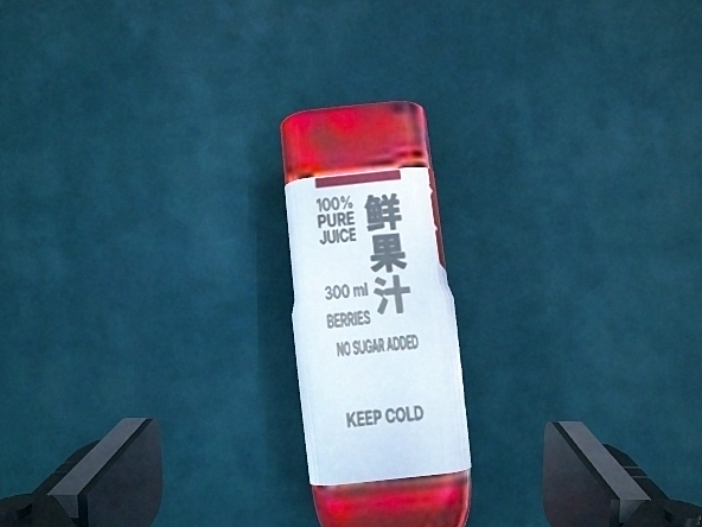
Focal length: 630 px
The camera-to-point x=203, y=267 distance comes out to 11 inches.
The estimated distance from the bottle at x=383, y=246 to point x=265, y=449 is 4 inches.
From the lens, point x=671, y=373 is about 11 inches away.
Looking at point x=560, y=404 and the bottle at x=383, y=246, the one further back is point x=560, y=404.
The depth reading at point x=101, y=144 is 12 inches.
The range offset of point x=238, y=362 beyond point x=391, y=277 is 2 inches.
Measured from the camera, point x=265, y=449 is 11 inches away.
